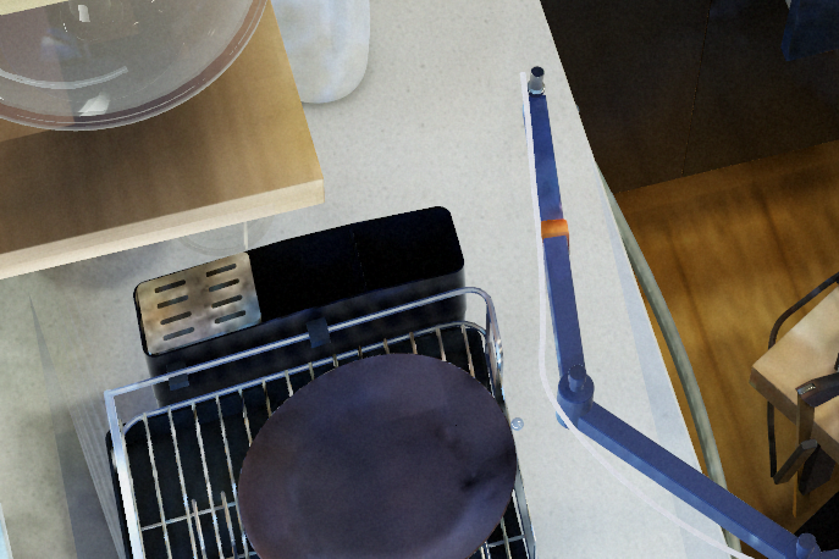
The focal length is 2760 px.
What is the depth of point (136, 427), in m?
2.442
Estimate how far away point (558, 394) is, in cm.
204.1
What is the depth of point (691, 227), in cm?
366.0
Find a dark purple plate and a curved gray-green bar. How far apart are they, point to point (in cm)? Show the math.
Dark purple plate: at (453, 452), depth ≈ 236.9 cm
Curved gray-green bar: at (664, 326), depth ≈ 267.1 cm
Gap in the image plane ≈ 22.7 cm
Depth gap = 267.1 − 236.9 = 30.2 cm
Straight-line distance = √(gap in the image plane² + depth gap²) = √(22.7² + 30.2²) = 37.8 cm
